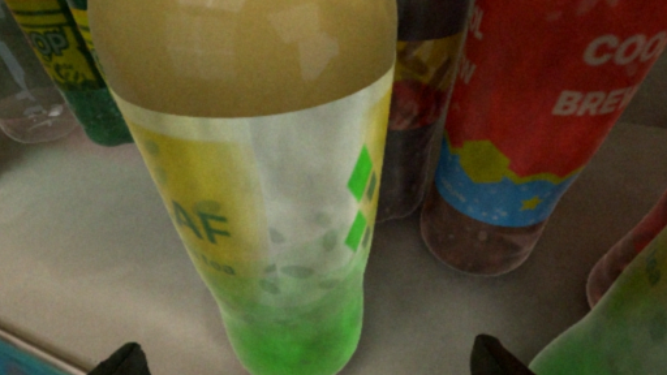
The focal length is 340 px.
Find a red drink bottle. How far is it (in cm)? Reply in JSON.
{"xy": [596, 41], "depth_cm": 10.4}
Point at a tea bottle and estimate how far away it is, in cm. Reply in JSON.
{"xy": [189, 57], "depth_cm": 5.1}
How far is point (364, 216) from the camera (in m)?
0.092
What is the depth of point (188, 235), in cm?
8.7
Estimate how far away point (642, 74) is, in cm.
11.6
